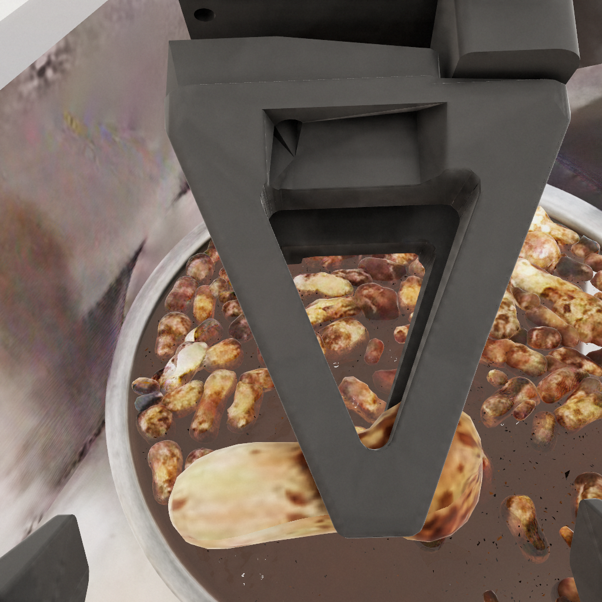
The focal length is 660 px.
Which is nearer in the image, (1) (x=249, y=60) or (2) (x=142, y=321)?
(1) (x=249, y=60)

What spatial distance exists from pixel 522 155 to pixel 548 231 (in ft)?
2.089

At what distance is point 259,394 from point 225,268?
0.494m

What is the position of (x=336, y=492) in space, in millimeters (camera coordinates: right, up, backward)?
(6, -33, -112)

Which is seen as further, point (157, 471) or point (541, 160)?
point (157, 471)

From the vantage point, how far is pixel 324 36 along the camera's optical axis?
13.2 centimetres

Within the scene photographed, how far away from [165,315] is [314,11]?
21.57 inches

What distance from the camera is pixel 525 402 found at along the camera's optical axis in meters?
0.571

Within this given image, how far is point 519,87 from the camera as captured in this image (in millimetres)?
106

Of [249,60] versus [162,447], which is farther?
[162,447]

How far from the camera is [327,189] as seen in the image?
11.4 centimetres

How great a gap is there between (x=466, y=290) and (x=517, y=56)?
3.8cm

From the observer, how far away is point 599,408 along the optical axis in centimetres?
56.2

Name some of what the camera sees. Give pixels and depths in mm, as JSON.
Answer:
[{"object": "blotchy elongated food", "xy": [358, 390], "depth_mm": 590}]

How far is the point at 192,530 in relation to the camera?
0.391ft

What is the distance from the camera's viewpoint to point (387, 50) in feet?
0.355

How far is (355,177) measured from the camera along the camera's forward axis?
11.4cm

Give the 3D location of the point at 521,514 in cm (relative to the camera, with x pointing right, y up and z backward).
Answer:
(17.2, -16.7, -51.6)
